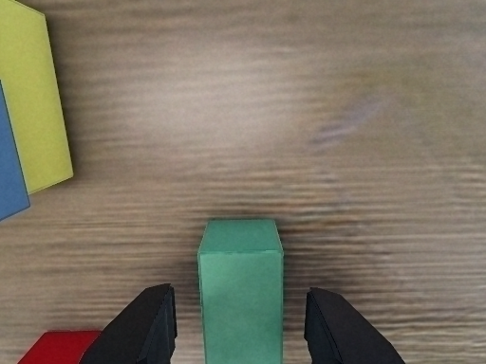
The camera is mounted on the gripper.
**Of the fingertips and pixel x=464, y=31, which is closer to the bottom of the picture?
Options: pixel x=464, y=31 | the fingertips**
the fingertips

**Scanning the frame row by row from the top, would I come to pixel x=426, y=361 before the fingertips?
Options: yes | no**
no

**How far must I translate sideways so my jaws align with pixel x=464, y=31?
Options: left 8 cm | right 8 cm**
right 8 cm

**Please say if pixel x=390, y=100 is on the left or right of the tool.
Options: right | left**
right

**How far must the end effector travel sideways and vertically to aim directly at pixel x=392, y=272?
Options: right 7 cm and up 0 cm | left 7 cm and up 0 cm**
right 7 cm and up 0 cm

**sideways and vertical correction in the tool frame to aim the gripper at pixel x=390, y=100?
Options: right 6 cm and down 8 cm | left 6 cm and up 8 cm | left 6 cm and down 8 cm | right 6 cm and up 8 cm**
right 6 cm and up 8 cm

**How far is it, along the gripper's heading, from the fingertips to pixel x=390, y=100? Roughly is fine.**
2 cm

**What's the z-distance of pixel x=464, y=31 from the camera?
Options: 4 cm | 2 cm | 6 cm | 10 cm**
10 cm

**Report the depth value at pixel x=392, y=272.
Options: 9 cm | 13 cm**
13 cm

